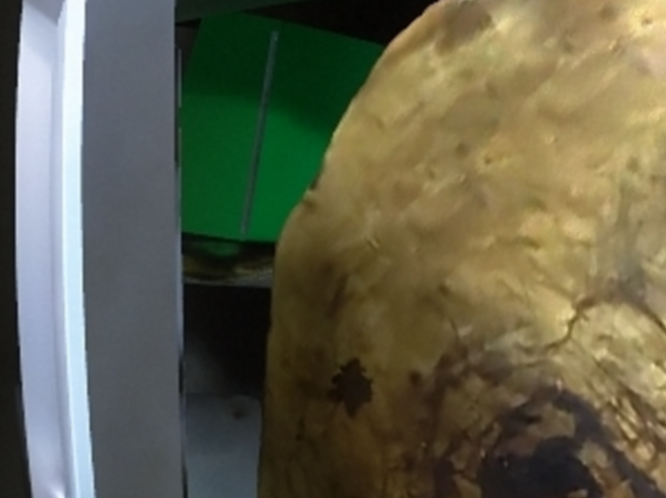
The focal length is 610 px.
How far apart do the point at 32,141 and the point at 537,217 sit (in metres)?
0.263

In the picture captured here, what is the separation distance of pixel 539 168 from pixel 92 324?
10.92 inches

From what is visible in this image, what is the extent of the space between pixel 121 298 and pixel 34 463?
0.263 m

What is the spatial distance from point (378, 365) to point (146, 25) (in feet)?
1.146

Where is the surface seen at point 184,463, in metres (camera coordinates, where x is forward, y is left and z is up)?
(0.138, 0.035, -0.052)

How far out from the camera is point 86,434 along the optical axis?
2.76 inches

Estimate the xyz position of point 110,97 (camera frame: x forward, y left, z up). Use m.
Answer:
(0.077, 0.030, 0.021)

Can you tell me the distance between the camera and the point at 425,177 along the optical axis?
15.03 inches

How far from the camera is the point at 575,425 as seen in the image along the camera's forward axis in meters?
0.274

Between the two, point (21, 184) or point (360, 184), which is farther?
point (360, 184)

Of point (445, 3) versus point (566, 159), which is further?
point (445, 3)

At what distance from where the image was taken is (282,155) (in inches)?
63.40

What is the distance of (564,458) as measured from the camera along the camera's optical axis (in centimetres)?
27.7

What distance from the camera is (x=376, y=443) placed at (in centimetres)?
40.7

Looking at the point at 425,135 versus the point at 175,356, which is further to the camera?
the point at 425,135

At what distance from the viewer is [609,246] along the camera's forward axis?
0.269m

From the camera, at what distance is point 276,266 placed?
54.2 centimetres
